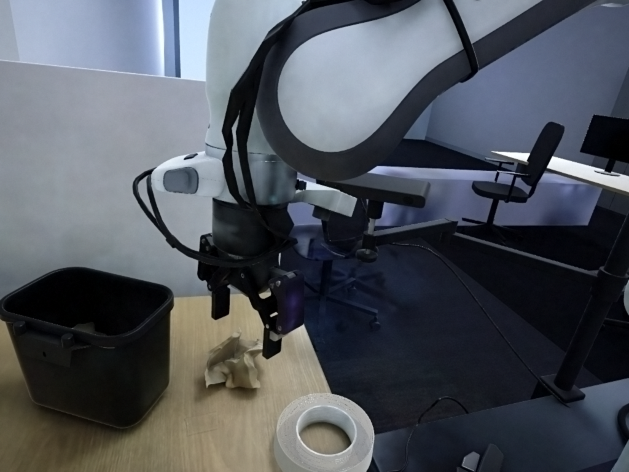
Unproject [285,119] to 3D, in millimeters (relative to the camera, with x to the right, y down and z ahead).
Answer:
(-17, -68, 226)

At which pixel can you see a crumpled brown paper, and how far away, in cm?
[233,372], 61.0 cm

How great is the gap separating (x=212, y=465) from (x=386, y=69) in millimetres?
495

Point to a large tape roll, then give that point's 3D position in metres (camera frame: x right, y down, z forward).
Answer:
(285, 433), at (-0.037, 0.256, 0.503)

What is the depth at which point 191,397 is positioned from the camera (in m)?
0.579

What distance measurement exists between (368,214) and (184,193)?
1.286 feet

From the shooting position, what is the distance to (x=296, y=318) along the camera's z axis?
380 millimetres

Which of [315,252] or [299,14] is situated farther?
[315,252]

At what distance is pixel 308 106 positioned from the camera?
0.217 m

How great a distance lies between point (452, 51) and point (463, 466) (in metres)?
0.636

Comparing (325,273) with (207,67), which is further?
(325,273)

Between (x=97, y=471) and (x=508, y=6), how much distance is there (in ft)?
1.962

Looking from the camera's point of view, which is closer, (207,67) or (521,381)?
(207,67)

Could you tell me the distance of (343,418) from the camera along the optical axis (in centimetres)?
54.8

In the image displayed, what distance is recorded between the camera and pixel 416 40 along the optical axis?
208mm

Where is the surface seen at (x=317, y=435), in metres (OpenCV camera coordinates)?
(0.005, 0.278, 0.541)

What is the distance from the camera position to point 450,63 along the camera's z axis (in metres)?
0.212

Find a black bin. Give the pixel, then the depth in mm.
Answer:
(138, 348), 471 mm

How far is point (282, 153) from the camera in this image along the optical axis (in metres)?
0.252

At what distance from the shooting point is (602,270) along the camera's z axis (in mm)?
697
